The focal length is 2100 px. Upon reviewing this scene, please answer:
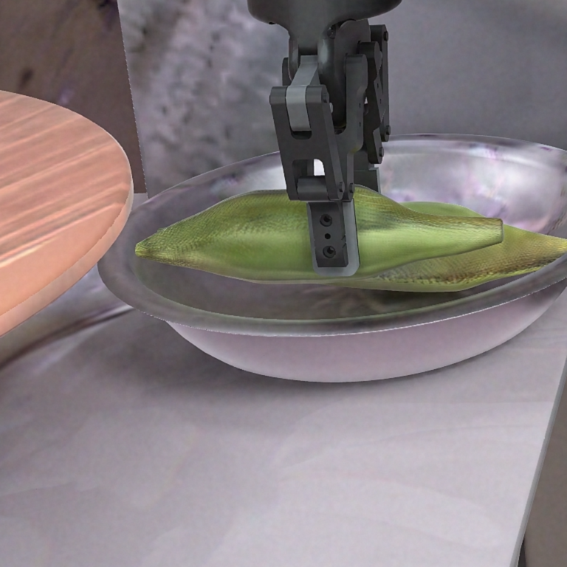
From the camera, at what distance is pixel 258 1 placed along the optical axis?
3.216 ft

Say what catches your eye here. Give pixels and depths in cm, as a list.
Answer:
- small green corn cob (265,229): 102.4 cm

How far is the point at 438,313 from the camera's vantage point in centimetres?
98.0

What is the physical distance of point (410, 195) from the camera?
47.43 inches

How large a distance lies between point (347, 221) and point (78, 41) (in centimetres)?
124.4

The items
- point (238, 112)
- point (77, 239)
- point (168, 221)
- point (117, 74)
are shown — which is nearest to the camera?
point (77, 239)

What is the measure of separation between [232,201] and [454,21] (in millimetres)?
254

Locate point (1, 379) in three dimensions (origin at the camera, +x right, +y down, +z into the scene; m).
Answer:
(-0.148, 0.050, 1.102)

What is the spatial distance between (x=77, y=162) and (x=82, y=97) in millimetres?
1298

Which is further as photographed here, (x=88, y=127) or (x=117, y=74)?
(x=117, y=74)

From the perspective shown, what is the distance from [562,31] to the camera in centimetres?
121.9

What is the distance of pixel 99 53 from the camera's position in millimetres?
2202

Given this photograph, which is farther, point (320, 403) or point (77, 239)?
point (320, 403)

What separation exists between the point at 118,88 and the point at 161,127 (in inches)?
36.69

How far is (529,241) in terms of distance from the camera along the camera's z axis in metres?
1.071

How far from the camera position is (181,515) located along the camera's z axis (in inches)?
36.94

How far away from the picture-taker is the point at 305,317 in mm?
1093

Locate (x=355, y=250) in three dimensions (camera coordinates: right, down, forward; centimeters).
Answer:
(3.5, -1.6, 100.8)
